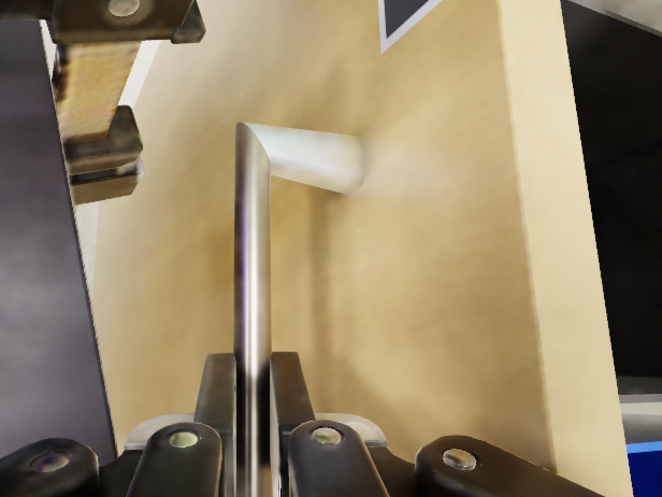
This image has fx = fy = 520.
**Question:** How far away does the spot at <418, 144> sit from the point where this was shot (centimeters)? No need to be exact. Answer in a sentence.
**Answer:** I'd estimate 13 centimeters.

**Question:** How far away does the spot at <227, 437> sit from the point where this was shot (centimeters)? No need to be exact. Answer in a sentence.
**Answer:** I'd estimate 9 centimeters.

**Question:** How far away does the spot at <224, 43> sit from the point where this was shot (centimeters)? No need to be exact. Answer in a sentence.
**Answer:** I'd estimate 26 centimeters.

